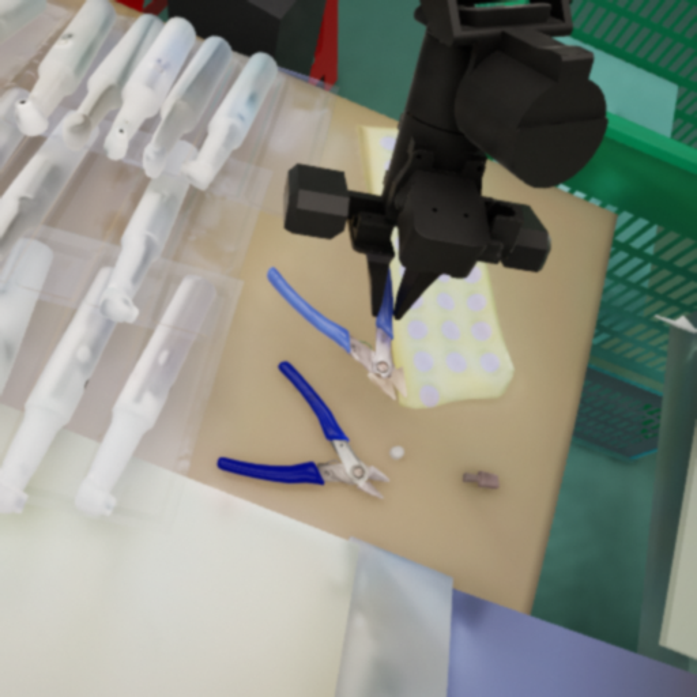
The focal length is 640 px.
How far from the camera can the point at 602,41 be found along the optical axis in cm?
112.0

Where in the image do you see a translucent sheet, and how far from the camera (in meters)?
(407, 620), 0.486 meters

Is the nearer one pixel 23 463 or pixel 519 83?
pixel 519 83

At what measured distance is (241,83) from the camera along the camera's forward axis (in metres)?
0.58

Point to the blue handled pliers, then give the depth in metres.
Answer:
[383, 375], 0.485 metres

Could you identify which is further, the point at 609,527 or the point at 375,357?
the point at 609,527

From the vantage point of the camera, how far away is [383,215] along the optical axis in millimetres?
440

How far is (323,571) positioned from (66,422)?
8.53 inches

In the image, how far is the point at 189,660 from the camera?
437 mm

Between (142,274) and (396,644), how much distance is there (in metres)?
0.34

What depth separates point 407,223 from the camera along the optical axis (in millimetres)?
387

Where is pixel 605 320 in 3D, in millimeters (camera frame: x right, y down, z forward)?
(398, -43, 997)

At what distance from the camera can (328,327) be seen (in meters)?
0.48

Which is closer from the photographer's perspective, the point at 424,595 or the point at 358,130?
the point at 424,595

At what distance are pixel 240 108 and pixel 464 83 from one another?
27.0 centimetres

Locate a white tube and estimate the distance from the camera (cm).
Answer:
(123, 428), 45.8 cm

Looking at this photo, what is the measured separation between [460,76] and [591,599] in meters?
1.23

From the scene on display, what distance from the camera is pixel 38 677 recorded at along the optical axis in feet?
1.36

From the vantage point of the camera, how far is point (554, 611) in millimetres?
1284

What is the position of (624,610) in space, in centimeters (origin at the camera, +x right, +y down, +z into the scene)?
(56.5, 53.7, 131.7)
